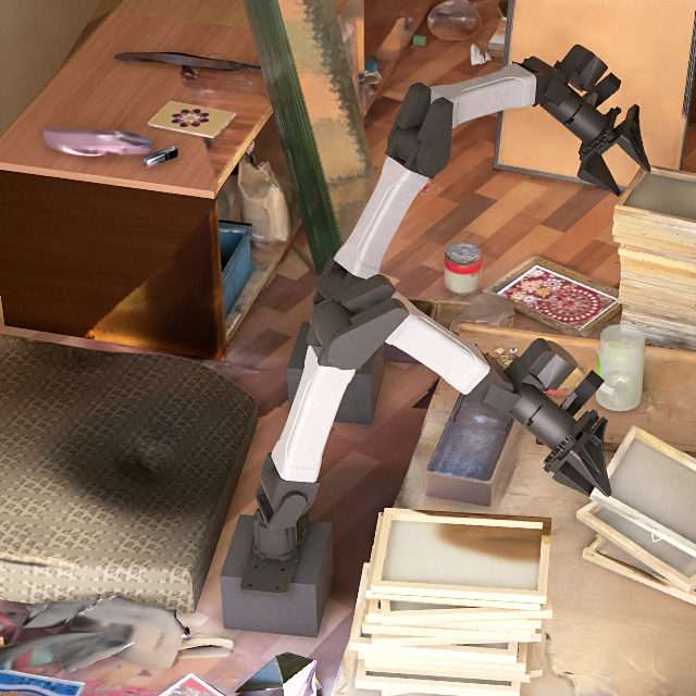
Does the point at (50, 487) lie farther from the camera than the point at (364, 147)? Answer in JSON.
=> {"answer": false}
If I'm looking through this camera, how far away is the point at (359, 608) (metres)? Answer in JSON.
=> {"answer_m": 2.66}
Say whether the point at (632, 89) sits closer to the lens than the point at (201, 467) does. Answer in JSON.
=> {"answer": false}
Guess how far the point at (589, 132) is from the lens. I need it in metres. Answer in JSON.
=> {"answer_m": 3.33}
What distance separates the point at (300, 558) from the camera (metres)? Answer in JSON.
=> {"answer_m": 2.87}
